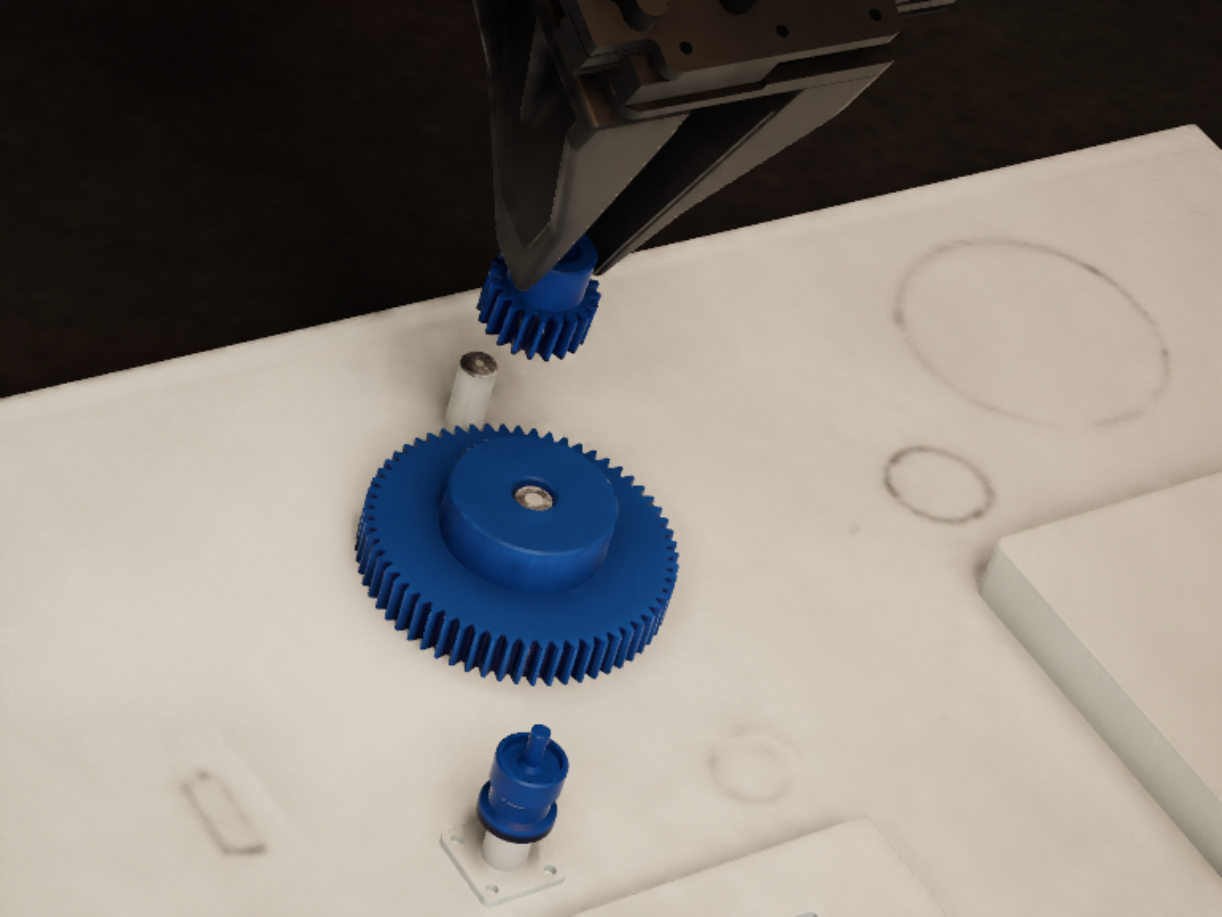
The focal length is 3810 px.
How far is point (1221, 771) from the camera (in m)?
0.726
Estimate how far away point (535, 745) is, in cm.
66.4
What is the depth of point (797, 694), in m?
0.736
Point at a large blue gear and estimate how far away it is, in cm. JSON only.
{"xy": [417, 515], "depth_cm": 73.3}
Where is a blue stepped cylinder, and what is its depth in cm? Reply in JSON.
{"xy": [514, 785], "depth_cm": 66.5}
